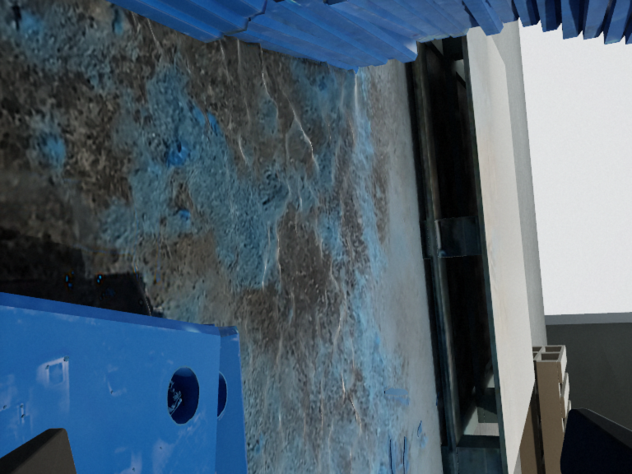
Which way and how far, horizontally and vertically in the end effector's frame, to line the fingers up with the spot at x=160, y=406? Aligning the claw with the spot at x=160, y=406 in the gripper's frame takes 96 millimetres left and 184 millimetres down.
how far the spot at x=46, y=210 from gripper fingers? The straight-line distance between the gripper tips and the spot at x=46, y=210 is 434 millimetres.
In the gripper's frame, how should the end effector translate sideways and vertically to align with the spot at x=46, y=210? Aligning the claw with the spot at x=46, y=210 in the gripper's frame takes 202 millimetres left and 95 millimetres down.
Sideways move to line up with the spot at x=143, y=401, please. The lateral move that lines the hand up with the spot at x=143, y=401 is 103 millimetres left.
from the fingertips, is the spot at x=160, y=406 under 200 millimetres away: no
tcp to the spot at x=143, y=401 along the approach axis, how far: Depth-wise, along the approach, the spot at x=143, y=401 lies in front of the fingers by 233 millimetres.
